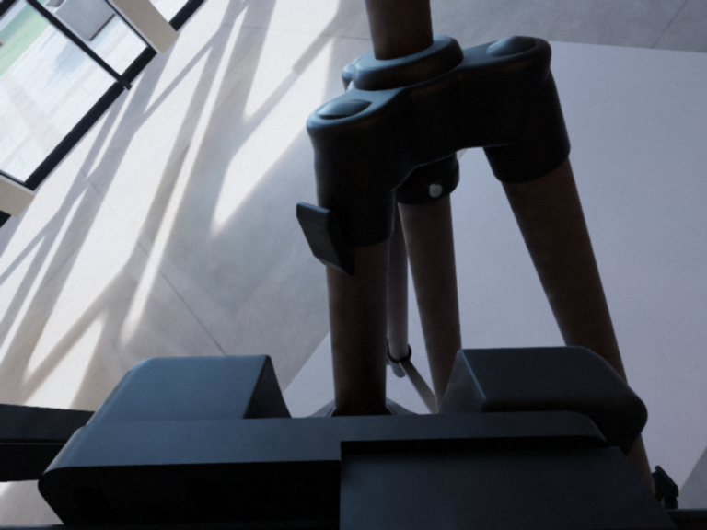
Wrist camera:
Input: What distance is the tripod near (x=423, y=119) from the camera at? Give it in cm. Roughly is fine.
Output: about 9 centimeters
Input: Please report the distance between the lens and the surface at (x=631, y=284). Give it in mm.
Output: about 417 millimeters
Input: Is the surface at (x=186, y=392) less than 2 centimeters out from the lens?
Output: no
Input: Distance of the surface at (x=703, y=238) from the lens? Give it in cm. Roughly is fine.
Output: about 41 centimeters
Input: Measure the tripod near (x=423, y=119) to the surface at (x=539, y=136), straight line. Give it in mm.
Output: about 31 millimeters
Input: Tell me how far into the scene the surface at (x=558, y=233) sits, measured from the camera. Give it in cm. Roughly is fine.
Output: about 11 centimeters
